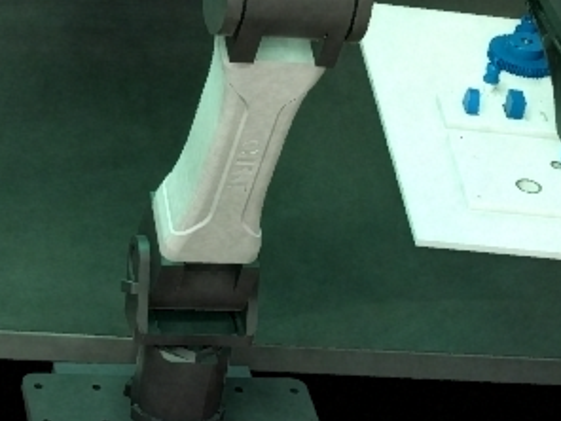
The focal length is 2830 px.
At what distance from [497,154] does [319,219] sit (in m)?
0.188

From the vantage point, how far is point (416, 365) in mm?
2072

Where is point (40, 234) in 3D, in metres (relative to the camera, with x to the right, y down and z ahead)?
(-0.177, 0.018, 2.103)

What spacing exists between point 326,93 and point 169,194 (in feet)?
1.780

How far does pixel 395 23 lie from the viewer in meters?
2.480

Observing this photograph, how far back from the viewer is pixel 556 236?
2225 millimetres

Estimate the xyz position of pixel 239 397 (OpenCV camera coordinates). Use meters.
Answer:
(-0.028, 0.128, 1.949)

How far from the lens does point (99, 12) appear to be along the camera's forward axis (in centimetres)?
241.1

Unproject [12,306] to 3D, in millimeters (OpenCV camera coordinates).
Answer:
(-190, 68, 2017)

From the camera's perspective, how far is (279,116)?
5.728ft

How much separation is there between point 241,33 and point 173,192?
7.55 inches

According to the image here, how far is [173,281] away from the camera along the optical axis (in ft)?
6.068

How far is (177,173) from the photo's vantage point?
1834 mm

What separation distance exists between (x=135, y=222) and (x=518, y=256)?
0.990 feet

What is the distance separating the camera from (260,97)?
172.6 cm

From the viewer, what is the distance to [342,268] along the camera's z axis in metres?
2.140
